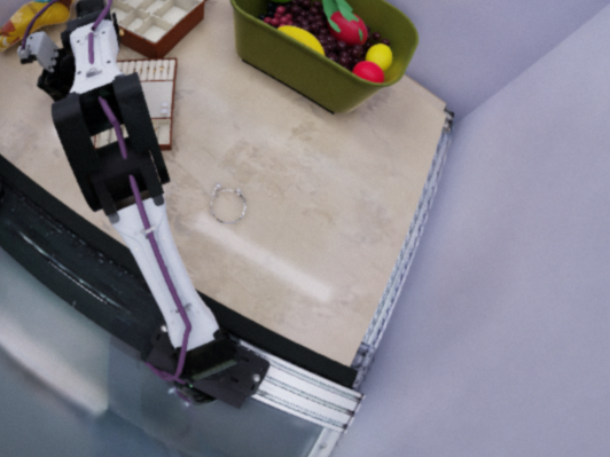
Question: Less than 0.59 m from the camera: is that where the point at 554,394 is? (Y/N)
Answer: Y

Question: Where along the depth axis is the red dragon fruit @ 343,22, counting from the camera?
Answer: 0.637 m

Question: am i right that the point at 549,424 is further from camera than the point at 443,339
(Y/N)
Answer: N

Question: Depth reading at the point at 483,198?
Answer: 0.602 m

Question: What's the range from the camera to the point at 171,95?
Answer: 0.606 m

